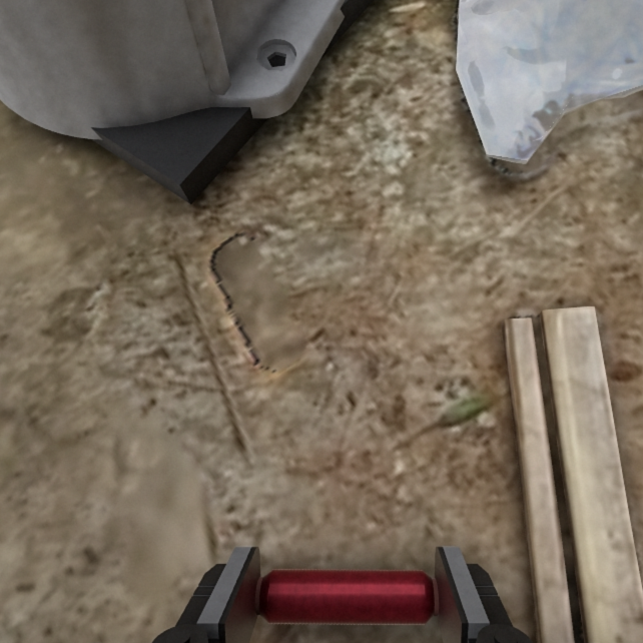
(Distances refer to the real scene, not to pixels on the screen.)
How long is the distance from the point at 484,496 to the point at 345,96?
18.6 cm

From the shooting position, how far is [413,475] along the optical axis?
16.4 centimetres

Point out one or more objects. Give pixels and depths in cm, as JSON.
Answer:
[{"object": "red thread spool", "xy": [372, 599], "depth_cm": 12.8}, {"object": "wooden slat", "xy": [543, 485], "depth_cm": 15.2}]

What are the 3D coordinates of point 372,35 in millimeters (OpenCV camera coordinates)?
(26, -135, 240)

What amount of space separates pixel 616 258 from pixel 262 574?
0.187 m

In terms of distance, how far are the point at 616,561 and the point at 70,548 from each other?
0.191 m

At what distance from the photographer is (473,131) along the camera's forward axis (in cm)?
21.6

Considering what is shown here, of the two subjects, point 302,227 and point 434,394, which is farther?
point 302,227

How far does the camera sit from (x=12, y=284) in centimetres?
20.8

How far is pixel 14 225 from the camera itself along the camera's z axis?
218 millimetres

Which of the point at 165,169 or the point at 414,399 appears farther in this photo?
the point at 165,169

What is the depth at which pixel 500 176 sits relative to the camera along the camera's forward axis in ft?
0.676

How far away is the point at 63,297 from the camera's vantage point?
0.667 feet

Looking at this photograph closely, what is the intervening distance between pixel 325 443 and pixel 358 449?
0.042 feet

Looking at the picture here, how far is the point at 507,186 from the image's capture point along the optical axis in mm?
204

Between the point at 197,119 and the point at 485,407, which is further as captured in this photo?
the point at 197,119

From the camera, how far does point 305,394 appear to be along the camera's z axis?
0.179 metres

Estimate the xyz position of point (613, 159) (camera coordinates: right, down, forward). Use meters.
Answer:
(0.130, -0.070, 0.204)
